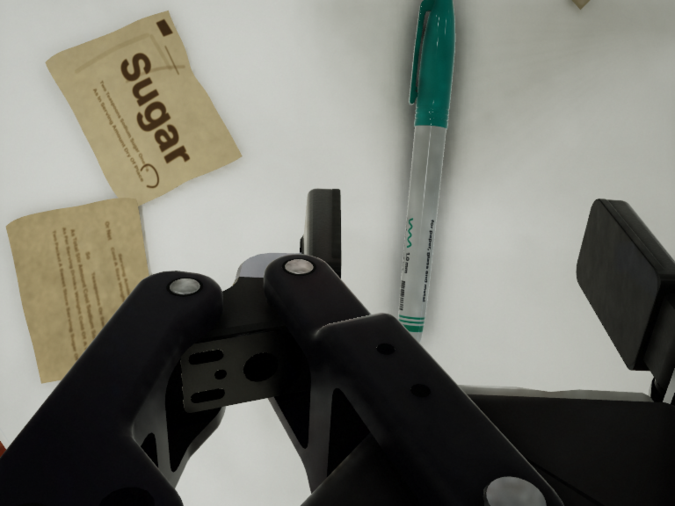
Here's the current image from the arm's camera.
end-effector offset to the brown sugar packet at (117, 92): Left: 11.1 cm, up: 0.2 cm, forward: 10.5 cm
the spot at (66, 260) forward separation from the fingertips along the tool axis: 7.5 cm
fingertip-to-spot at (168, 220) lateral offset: Left: 9.3 cm
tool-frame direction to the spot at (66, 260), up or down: Down
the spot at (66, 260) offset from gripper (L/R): Left: 13.0 cm
